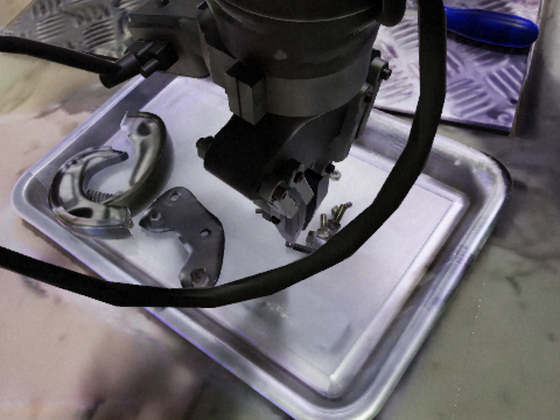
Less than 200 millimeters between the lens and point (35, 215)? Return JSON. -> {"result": false}
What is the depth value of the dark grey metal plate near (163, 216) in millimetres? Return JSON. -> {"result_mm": 377}
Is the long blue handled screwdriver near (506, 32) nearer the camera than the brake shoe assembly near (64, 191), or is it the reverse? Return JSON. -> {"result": "brake shoe assembly"}
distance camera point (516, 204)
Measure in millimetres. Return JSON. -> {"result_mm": 359}
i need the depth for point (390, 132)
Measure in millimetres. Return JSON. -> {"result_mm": 387}
